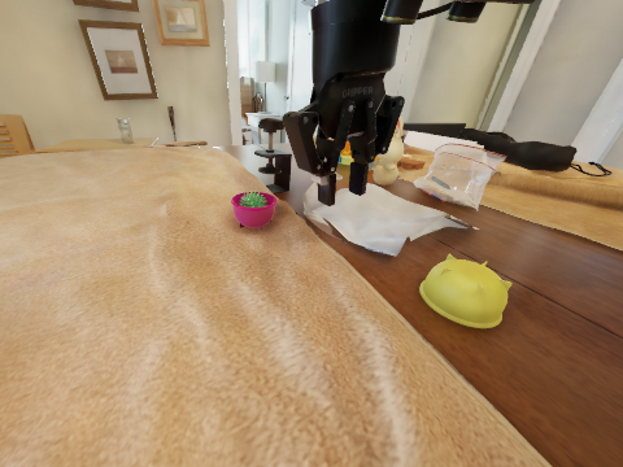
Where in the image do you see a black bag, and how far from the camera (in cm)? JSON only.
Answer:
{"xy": [553, 158], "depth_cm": 65.4}

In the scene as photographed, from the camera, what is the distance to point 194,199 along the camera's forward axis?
0.369m

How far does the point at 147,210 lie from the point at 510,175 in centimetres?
65.3

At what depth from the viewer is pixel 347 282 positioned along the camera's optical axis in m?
0.233

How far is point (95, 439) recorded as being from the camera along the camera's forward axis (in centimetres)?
10.2

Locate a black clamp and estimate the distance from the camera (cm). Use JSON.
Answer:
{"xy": [282, 166], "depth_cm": 45.3}

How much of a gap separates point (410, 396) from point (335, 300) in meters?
0.083

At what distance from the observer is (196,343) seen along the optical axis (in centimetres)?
15.3

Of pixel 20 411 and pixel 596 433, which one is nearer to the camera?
pixel 20 411

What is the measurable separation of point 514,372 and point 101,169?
0.720 m

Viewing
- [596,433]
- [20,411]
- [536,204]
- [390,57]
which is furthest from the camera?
[536,204]

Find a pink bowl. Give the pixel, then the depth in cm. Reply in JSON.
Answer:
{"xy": [243, 215], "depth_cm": 29.0}

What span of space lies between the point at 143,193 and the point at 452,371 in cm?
46.8

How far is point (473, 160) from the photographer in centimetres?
42.7

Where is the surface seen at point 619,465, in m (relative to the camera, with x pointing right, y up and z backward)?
(0.147, -0.114, -0.149)

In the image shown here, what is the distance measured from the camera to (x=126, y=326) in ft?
0.511

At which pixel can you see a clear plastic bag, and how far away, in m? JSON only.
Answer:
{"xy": [449, 180], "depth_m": 0.470}

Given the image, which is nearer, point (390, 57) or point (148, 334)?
point (148, 334)

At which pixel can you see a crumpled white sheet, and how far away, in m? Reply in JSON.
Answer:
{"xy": [365, 219], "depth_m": 0.352}

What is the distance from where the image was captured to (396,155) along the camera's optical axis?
49.0 centimetres

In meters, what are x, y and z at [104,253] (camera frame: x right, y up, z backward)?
(-0.224, -0.022, -0.225)

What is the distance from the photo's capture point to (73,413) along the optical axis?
0.355 feet

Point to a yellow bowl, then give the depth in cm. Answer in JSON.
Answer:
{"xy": [484, 292], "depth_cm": 21.0}
